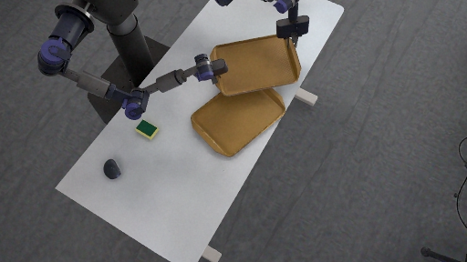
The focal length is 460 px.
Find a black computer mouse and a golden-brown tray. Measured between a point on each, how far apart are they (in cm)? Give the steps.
Black computer mouse: pixel (110, 170), depth ≈ 215.9 cm
Golden-brown tray: pixel (249, 110), depth ≈ 228.6 cm
Offset in the image plane ≈ 71.8 cm
Depth offset = 228.6 − 215.9 = 12.7 cm
Straight-line distance = √(offset in the image plane² + depth offset²) = √(71.8² + 12.7²) = 72.9 cm
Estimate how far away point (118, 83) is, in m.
2.829
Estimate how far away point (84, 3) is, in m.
1.948
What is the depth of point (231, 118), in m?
2.272
